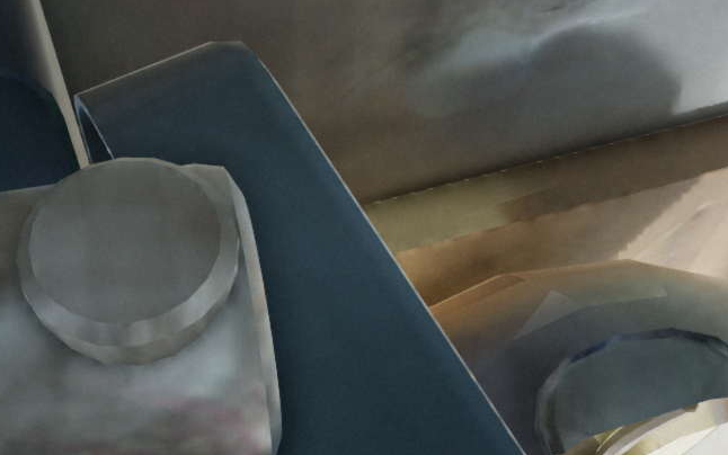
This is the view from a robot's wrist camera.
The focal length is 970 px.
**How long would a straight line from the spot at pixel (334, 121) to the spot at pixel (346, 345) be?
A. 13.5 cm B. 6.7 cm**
A

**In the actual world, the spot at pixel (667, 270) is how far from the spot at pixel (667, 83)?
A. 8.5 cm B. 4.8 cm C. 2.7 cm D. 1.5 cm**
B

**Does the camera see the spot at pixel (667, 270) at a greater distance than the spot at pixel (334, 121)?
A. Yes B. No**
A

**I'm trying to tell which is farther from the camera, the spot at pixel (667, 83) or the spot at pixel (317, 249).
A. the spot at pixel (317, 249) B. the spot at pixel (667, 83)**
B

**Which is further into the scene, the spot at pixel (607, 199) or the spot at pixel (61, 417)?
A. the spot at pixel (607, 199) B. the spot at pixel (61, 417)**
A

